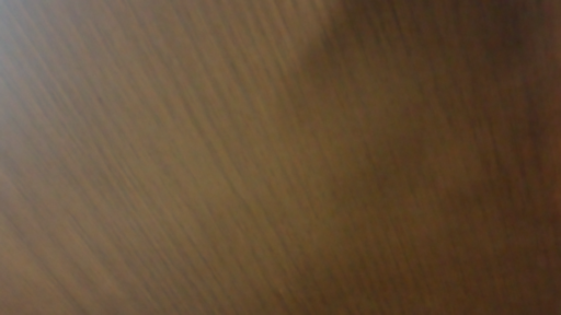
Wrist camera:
the spot at (464, 208) depth value:
8.3 inches
depth reading for the spot at (8, 208):
8.0 inches
depth at the spot at (315, 170):
7.8 inches
the spot at (227, 261) or the spot at (353, 81) farther away:
The spot at (227, 261)
the spot at (397, 162) z-depth:
7.8 inches
the spot at (311, 187) camera distance:
8.0 inches
Euclidean distance the spot at (353, 81) to the spot at (397, 162):
1.3 inches
